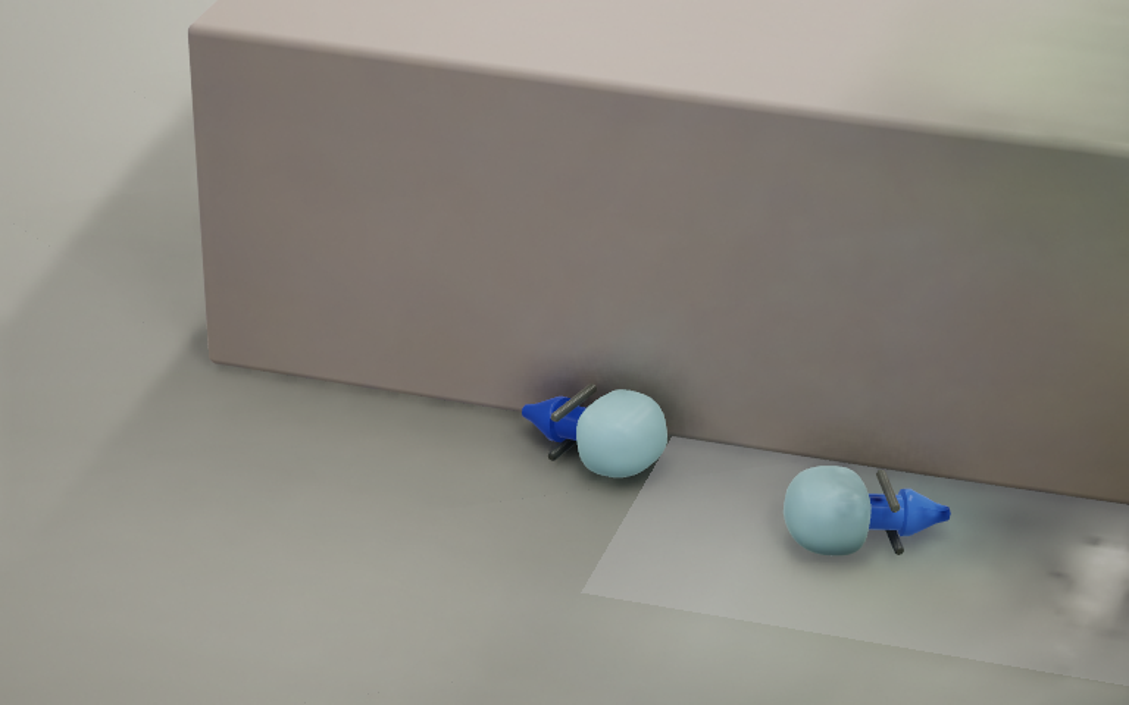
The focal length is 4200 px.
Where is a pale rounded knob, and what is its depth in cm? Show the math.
Pixel: (834, 508)
Endpoints: (783, 510), (949, 510)
Apparent size = 949 − 783 = 166 px
Actual size ≈ 2.4 cm
Distance = focal length × actual size / apparent size = 4200 × 2.4 / 166 = 60.7 cm
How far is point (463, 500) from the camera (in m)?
0.608
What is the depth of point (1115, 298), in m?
0.587
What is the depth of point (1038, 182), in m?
0.581
